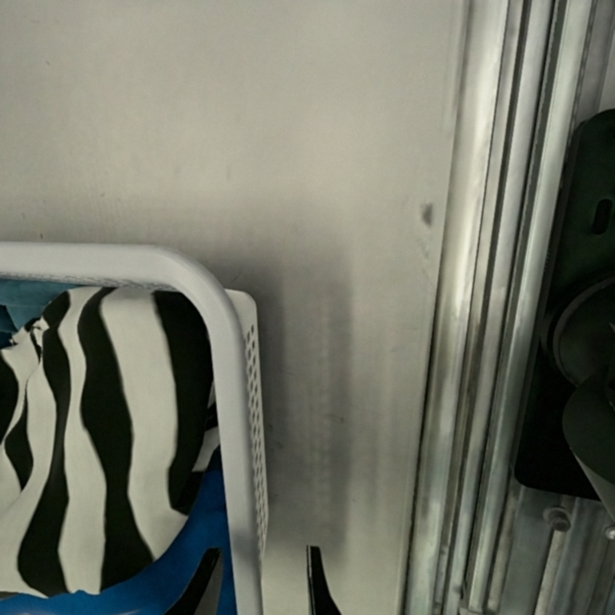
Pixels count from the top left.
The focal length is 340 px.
Point [270, 98] is how far from the camera? [millimetres] Answer in JSON.

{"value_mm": 196}

Tell me the distance between point [196, 345] and the white plastic basket at [246, 465]. [millimetres] Answer in JSON.

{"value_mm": 52}

How far away does point [311, 402] sit from the point where this was shot? [millimetres] Answer in JSON.

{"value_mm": 242}

